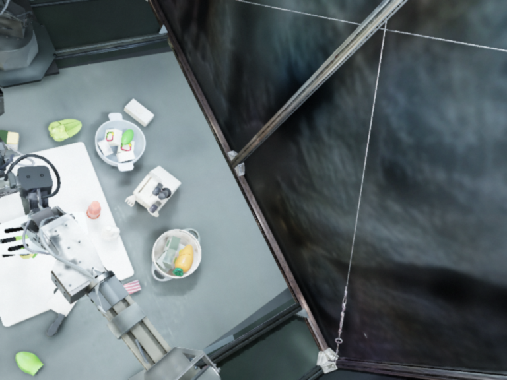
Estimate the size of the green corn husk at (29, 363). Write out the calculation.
Actual size ≈ 5.5 cm
Opposite edges: (17, 353), (37, 370)
Apparent size = √((37 - 17)² + (370 - 353)²) = 26 px
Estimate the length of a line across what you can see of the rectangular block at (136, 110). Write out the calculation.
Actual size ≈ 7.1 cm
Opposite edges: (128, 104), (149, 121)
Apparent size = √((149 - 128)² + (121 - 104)²) = 27 px
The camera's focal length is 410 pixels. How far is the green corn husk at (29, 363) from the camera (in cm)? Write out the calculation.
Distance = focal length · actual size / apparent size = 410 · 5.5 / 26 = 86.7 cm
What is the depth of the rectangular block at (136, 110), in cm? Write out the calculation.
Distance = focal length · actual size / apparent size = 410 · 7.1 / 27 = 107.8 cm
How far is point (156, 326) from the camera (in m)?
0.969
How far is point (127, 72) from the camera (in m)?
1.137
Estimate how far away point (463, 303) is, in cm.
70.2
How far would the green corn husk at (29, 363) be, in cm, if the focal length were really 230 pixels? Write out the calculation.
Distance = focal length · actual size / apparent size = 230 · 5.5 / 26 = 48.7 cm
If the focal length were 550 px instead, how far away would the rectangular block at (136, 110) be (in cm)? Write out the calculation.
Distance = focal length · actual size / apparent size = 550 · 7.1 / 27 = 144.6 cm
